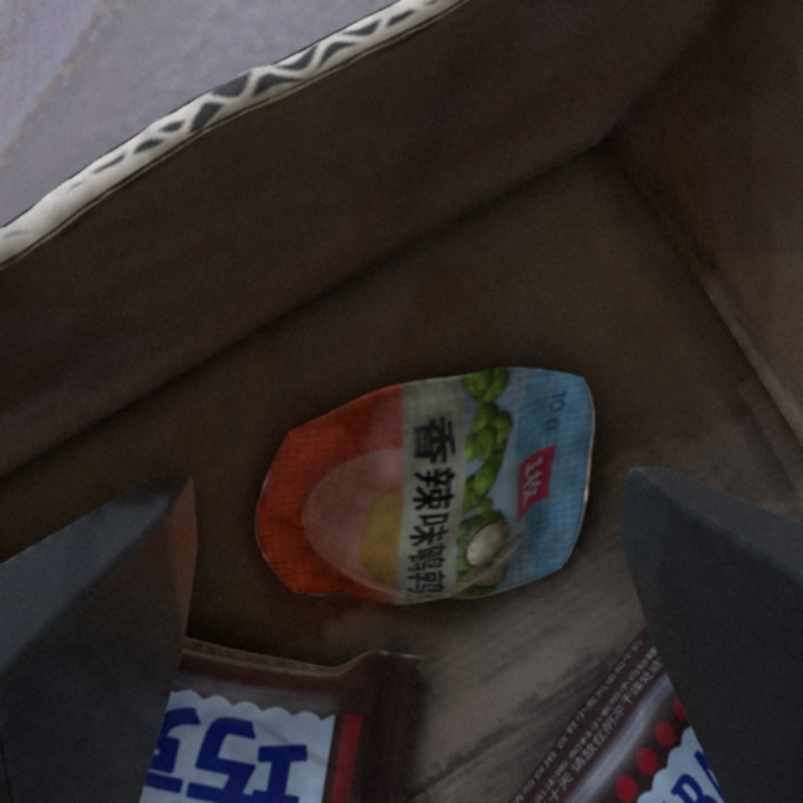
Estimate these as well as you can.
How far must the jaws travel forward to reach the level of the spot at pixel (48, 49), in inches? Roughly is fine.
The along-axis distance from the fingertips to the spot at pixel (48, 49) works out to 2 in.
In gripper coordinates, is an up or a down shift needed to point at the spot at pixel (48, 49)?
In the gripper's frame, pointing straight at the spot at pixel (48, 49) requires the gripper to move up.
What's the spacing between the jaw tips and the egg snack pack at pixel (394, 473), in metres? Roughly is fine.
The Euclidean distance from the gripper fingertips to the egg snack pack at pixel (394, 473) is 0.01 m.
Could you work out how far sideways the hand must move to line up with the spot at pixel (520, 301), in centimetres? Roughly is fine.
In the left-right direction, the spot at pixel (520, 301) is displaced from the claw by 2 cm right.
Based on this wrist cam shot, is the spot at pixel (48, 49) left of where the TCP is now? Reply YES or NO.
YES
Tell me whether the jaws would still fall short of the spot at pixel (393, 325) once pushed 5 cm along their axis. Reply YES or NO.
NO
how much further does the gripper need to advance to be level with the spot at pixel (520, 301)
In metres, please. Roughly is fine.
Along the gripper's pointing direction, the spot at pixel (520, 301) lies ahead of the fingertips by 0.04 m.
